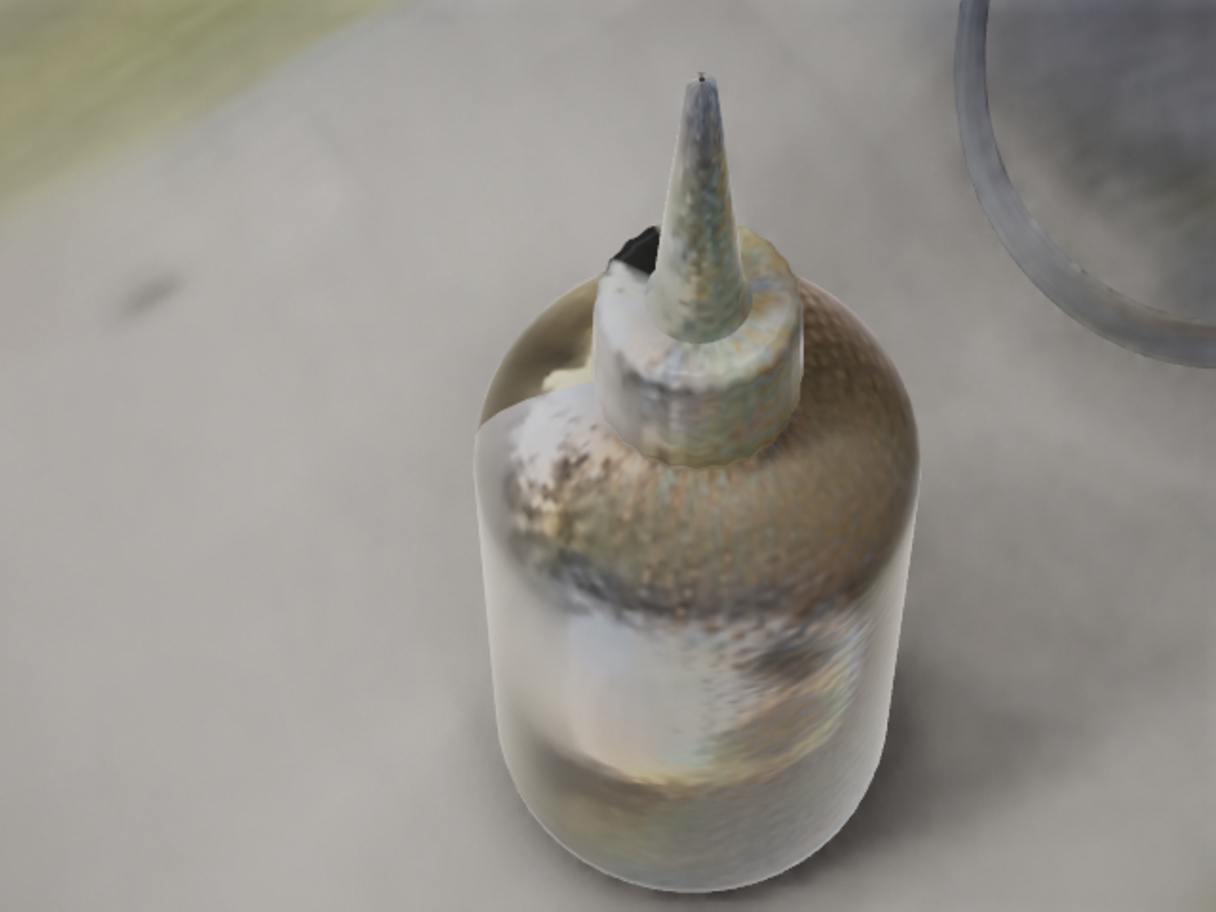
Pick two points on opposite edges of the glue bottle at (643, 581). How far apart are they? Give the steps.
Physical span ≈ 5.7 cm
Endpoints: (484, 580), (906, 584)
Span in the image = sqrt((906 - 484)^2 + (584 - 580)^2) = 422 px
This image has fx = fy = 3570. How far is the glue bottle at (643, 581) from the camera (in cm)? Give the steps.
Depth = focal length * physical span / span in the image = 3570 * 5.7 / 422 = 48.2 cm
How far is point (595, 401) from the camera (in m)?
0.464
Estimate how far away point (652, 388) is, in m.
0.443
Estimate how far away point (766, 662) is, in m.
0.471
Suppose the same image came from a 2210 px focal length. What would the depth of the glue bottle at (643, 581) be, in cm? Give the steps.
Depth = focal length * physical span / span in the image = 2210 * 5.7 / 422 = 29.9 cm
